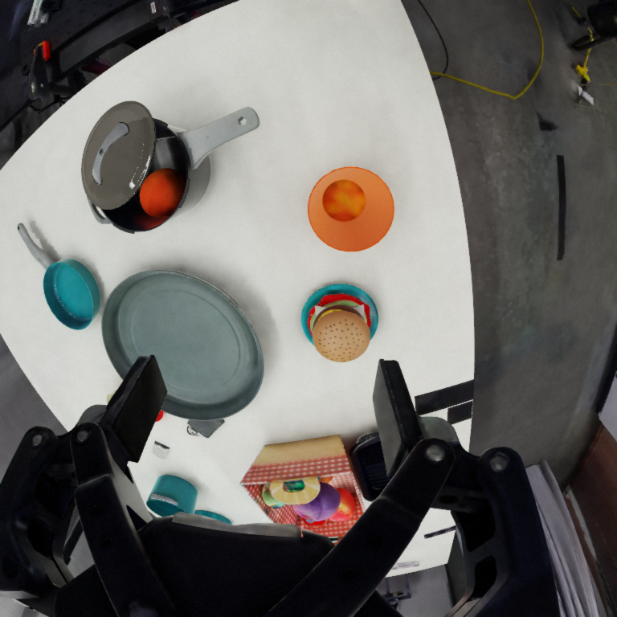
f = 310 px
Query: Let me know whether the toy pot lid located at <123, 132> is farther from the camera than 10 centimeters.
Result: Yes
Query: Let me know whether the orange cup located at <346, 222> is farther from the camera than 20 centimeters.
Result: Yes
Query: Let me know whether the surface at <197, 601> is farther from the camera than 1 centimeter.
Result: Yes
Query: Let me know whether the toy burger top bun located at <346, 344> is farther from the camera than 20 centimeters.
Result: Yes
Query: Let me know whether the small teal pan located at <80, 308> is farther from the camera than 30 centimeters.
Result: Yes
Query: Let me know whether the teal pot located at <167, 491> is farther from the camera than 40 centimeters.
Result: Yes
